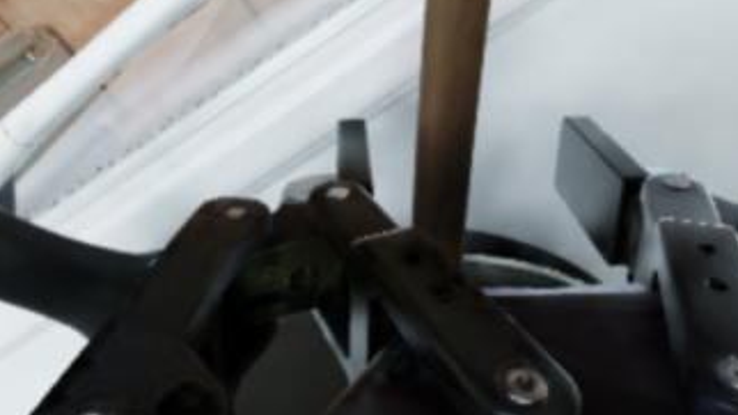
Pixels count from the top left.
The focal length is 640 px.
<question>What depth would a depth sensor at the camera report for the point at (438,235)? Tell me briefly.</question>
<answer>184 millimetres, roughly.</answer>
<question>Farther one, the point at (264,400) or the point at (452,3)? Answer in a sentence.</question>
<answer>The more distant is the point at (264,400).</answer>
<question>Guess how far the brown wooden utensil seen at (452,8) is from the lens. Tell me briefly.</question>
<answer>138 millimetres.</answer>
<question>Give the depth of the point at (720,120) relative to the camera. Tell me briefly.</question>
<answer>Close to 236 millimetres.</answer>
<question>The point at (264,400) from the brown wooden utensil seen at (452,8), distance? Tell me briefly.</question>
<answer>About 182 millimetres apart.</answer>
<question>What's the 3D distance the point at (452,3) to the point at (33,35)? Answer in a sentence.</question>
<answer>I get 1117 millimetres.</answer>
